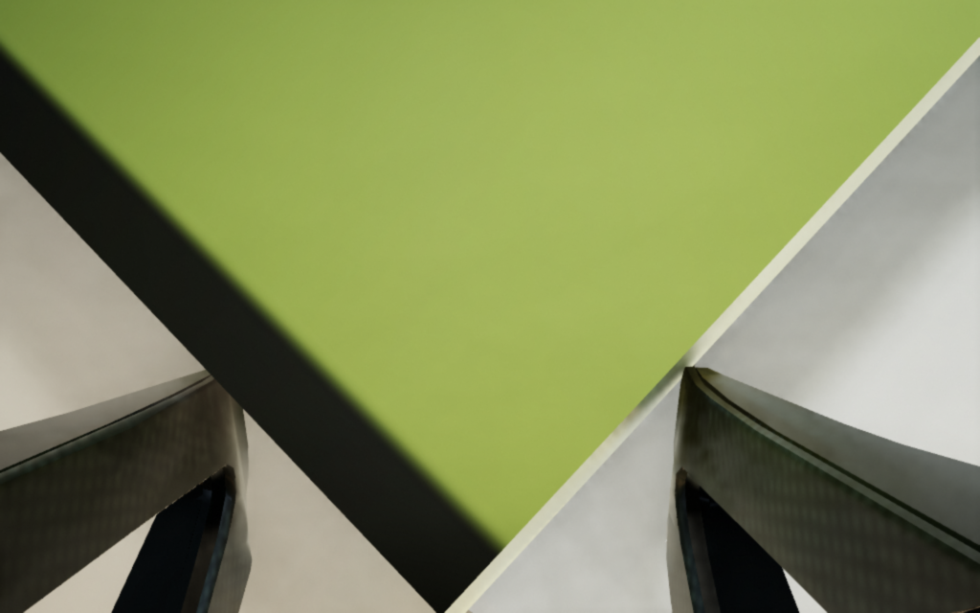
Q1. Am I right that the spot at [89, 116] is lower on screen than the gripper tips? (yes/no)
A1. No.

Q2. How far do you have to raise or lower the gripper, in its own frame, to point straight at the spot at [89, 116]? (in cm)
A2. Shift 3.3 cm up.

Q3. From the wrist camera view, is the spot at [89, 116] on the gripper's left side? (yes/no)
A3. yes

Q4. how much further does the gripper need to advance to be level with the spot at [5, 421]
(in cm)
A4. 5.9 cm.

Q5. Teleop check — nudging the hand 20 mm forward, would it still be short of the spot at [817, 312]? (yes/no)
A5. yes

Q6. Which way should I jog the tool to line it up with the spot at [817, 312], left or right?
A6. I'd say right.

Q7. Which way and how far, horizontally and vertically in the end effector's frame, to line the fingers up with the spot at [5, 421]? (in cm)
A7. It's 9.0 cm left and 3.9 cm down.

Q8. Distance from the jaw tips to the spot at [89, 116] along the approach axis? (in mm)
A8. Roughly 6 mm.

